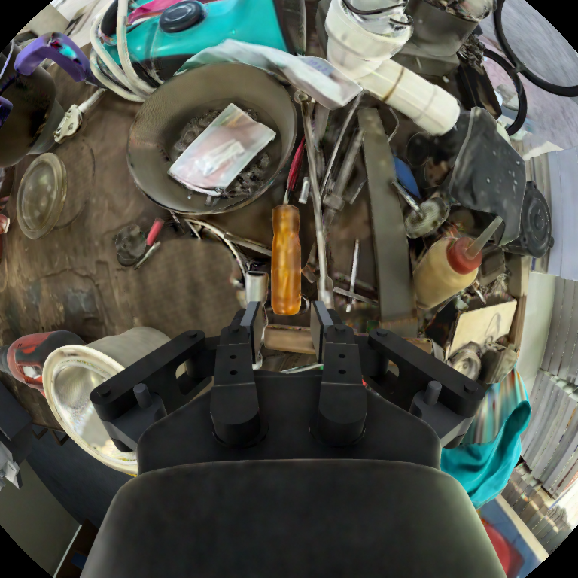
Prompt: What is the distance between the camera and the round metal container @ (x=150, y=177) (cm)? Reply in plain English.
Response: Somewhere near 19.1 cm.

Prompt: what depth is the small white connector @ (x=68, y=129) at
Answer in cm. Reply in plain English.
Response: 17.3 cm.

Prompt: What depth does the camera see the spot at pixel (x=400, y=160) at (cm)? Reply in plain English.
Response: Close to 21.4 cm.

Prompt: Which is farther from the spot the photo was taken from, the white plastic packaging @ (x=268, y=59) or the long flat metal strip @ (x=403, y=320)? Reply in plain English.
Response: It would be the long flat metal strip.

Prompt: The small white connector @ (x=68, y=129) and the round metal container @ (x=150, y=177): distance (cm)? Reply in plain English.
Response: Somewhere around 15.2 cm.

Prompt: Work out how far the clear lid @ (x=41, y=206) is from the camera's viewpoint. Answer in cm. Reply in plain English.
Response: Somewhere near 18.8 cm.

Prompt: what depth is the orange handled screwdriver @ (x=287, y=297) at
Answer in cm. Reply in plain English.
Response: Roughly 21.0 cm from the viewpoint.

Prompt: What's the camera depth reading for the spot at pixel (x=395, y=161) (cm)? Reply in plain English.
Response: 21.3 cm, roughly.

